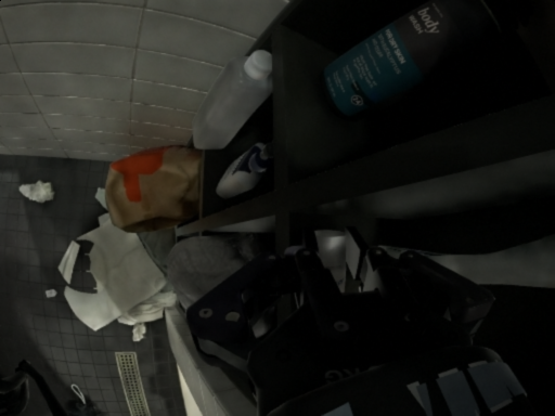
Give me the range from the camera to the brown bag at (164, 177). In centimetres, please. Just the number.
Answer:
42.1
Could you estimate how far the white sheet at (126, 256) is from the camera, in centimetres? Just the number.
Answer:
56.7
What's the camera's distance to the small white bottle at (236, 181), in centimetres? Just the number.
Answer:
31.5
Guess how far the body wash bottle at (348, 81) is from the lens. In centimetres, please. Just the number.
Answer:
18.6
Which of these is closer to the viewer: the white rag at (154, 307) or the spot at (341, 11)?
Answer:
spot at (341, 11)
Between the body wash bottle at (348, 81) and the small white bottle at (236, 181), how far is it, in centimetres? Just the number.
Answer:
19.1
